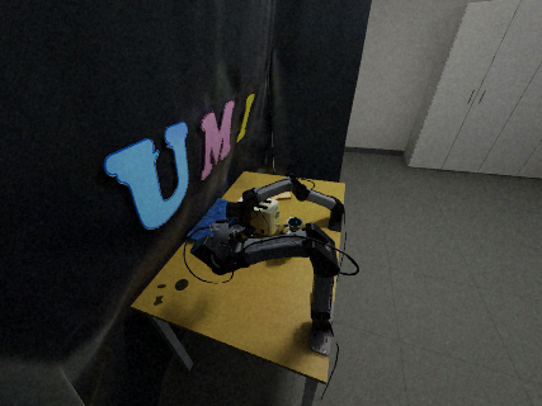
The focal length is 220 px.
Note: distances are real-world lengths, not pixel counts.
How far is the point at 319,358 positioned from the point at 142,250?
2.278 ft

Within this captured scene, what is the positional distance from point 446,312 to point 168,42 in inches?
86.45

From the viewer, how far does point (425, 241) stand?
7.114 feet

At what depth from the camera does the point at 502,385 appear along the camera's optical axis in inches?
51.03

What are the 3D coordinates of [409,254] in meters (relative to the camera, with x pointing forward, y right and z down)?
(2.049, 1.230, 0.462)

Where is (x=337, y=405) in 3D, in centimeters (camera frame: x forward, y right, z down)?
(122.0, 35.2, 110.1)

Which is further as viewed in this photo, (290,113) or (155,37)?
(290,113)

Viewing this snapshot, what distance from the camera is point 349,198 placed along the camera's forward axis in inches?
108.90

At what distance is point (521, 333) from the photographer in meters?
1.514

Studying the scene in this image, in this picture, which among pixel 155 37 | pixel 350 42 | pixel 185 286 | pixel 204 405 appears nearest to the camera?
pixel 155 37

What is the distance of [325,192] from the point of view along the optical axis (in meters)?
1.545

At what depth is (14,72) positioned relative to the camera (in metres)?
0.301

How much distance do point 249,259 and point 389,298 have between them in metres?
1.557

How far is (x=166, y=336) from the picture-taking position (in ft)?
3.513

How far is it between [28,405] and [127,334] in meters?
0.754

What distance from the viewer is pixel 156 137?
0.643m

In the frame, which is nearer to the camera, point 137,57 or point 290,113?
point 137,57

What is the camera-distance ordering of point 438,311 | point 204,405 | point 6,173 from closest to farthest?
point 6,173 → point 204,405 → point 438,311

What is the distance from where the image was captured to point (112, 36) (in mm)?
424

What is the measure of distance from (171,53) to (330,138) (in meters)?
1.537

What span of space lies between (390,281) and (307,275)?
3.887ft

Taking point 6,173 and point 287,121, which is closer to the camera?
point 6,173

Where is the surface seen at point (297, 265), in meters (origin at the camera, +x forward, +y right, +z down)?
(1.050, 0.121, 0.297)
